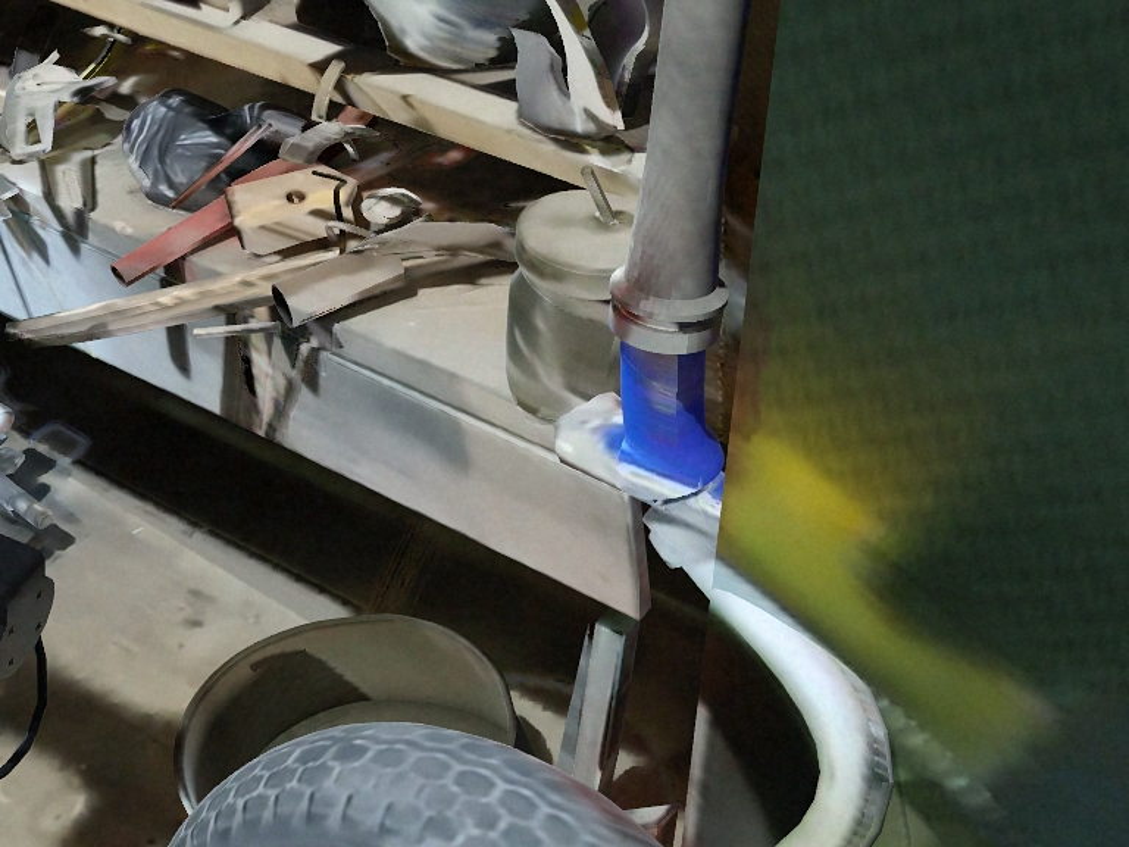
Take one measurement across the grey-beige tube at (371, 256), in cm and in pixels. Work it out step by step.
Actual size ~ 13.0 cm
Endpoints: (272, 286), (481, 223)
Size in the image = sqrt((481 - 272)**2 + (286 - 223)**2) = 218 px
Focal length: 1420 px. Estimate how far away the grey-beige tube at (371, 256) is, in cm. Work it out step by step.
Depth = focal length * actual size / size in the image = 1420 * 13.0 / 218 = 84.7 cm
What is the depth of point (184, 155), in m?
0.887
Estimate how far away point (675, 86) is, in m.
0.512
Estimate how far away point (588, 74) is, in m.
0.692
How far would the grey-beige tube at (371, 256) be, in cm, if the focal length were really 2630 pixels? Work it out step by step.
Depth = focal length * actual size / size in the image = 2630 * 13.0 / 218 = 156.8 cm
